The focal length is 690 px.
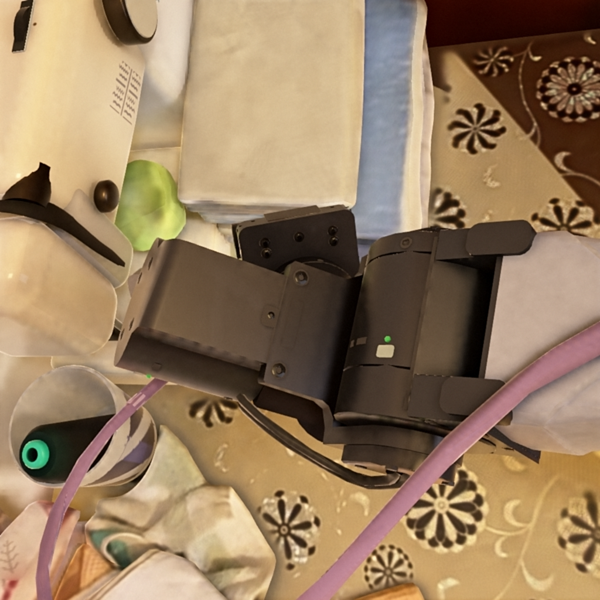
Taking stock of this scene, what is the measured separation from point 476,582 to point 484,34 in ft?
1.812

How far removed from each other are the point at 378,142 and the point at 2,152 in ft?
1.027

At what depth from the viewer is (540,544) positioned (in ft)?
1.763

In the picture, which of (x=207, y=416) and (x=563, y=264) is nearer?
(x=563, y=264)

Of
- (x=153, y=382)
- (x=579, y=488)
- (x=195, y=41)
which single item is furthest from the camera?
(x=195, y=41)

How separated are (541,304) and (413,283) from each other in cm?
4.4

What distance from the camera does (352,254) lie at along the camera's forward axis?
38.6 cm

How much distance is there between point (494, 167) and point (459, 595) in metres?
0.380

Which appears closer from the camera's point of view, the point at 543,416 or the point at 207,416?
the point at 543,416

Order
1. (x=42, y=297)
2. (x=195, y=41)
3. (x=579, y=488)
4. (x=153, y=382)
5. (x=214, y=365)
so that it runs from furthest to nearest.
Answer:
(x=195, y=41)
(x=579, y=488)
(x=42, y=297)
(x=153, y=382)
(x=214, y=365)

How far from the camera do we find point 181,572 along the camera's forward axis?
0.542 meters

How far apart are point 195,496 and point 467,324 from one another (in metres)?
0.405

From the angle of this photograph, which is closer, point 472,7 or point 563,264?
point 563,264

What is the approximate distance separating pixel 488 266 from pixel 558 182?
18.01 inches

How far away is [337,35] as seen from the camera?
0.560m

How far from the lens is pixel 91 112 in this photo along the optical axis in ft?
1.502

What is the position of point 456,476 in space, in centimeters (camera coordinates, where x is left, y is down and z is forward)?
(-12.9, 14.5, 56.8)

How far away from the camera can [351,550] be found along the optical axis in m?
0.201

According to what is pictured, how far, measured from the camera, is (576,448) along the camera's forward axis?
216 millimetres

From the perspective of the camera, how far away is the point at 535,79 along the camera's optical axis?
67.7 cm

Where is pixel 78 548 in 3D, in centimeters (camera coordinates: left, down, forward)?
(18.0, 20.3, 56.0)

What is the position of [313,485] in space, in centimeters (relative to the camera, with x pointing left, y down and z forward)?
(-1.2, 15.9, 59.0)

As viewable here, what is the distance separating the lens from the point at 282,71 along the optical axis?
22.16 inches
